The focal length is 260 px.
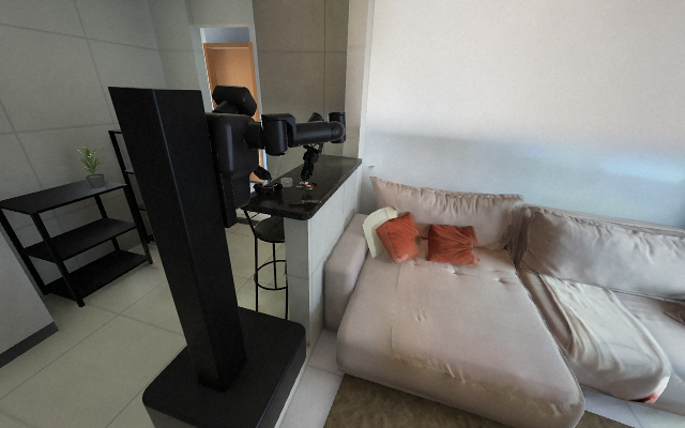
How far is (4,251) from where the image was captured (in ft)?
4.879

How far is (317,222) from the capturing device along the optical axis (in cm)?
151.1

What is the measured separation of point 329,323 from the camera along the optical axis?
1.940 metres

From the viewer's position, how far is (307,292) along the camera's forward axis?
1576 mm

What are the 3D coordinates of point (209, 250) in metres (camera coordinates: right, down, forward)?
(-0.483, 0.134, 0.937)

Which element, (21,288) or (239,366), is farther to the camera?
(21,288)

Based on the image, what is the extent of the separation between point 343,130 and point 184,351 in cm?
138.3

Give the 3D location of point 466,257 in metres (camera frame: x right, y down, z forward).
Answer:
(1.006, 0.353, 2.104)

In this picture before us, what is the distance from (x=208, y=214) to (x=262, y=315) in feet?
3.055

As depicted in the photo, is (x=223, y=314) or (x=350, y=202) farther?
(x=350, y=202)

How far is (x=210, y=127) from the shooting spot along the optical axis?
0.851 metres

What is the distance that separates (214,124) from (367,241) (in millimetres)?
1471

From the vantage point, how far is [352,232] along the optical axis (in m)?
2.130

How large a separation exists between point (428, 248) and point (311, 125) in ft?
5.297

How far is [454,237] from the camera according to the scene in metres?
2.175

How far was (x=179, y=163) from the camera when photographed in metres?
0.759

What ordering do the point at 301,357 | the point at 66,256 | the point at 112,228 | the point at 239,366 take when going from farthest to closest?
the point at 112,228 > the point at 66,256 > the point at 301,357 > the point at 239,366
